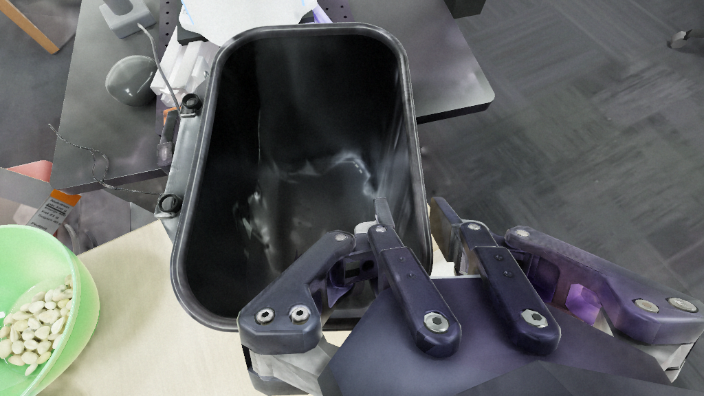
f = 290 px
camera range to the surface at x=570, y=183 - 114.0 centimetres
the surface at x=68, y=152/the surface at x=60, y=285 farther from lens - the surface at x=68, y=152
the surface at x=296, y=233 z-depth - 30.9 centimetres
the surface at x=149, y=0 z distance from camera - 49.7 centimetres
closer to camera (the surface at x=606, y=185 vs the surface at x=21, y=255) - the surface at x=21, y=255
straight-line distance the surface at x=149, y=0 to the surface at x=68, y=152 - 30.6 centimetres
